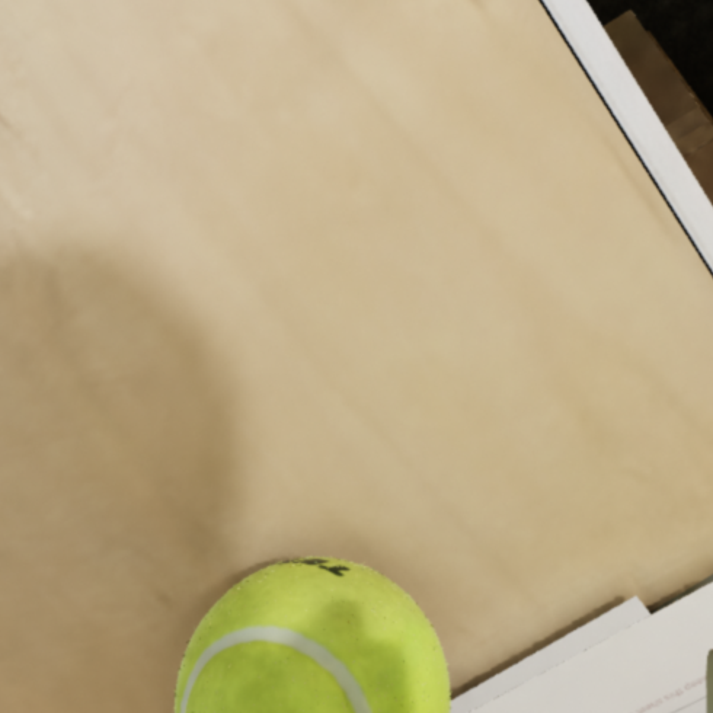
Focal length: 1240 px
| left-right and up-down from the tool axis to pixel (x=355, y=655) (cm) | 0.5 to the left / 4.0 down |
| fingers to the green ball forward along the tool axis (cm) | 12.6 |
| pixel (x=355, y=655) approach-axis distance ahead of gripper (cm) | 13.0 |
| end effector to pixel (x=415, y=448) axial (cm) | 16.7 |
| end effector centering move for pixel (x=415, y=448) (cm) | 0.8 to the right / 0.0 up |
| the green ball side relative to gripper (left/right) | left |
